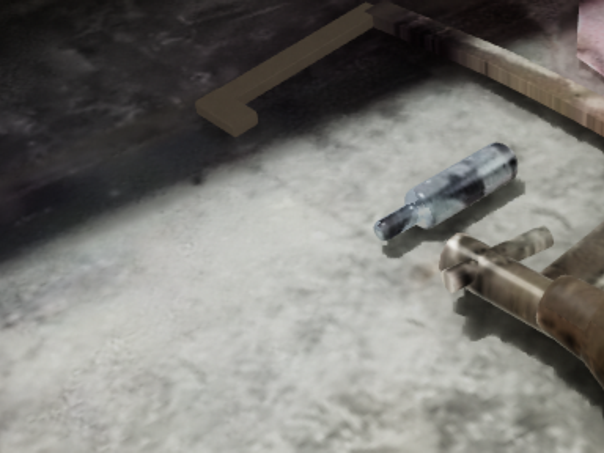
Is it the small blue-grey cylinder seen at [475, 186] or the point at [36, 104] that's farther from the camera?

point at [36, 104]

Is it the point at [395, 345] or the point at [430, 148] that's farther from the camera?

point at [430, 148]

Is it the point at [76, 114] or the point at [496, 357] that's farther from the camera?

point at [76, 114]

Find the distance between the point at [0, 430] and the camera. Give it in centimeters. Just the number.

24.6

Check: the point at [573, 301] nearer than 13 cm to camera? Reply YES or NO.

NO

